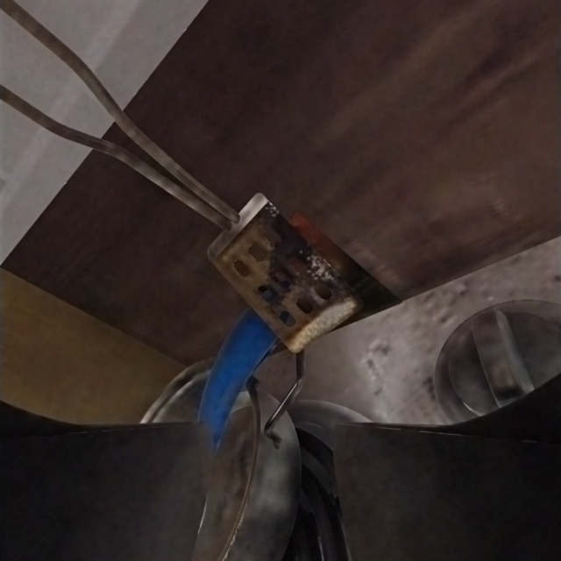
line length the slotted spatula located at x=320, y=271 to the point at x=49, y=296:
168 millimetres
the slotted spatula located at x=320, y=271 distance to camera:
103 millimetres
the point at x=388, y=343 range from camera:
174 millimetres
the point at x=502, y=283 distance from viewpoint:
151 millimetres
camera-to-point at x=49, y=296 distance:
207 millimetres
lens-to-point at x=138, y=474 distance:
53 millimetres
the point at x=162, y=547 distance from lens:
63 millimetres
